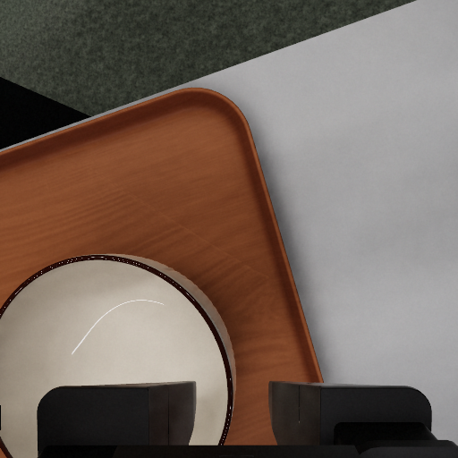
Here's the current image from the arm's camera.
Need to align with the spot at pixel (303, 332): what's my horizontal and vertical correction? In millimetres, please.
right 38 / up 10

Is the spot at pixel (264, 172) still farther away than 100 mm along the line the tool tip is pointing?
no

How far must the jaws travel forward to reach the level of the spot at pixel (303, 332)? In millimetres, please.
53

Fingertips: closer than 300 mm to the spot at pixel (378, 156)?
yes

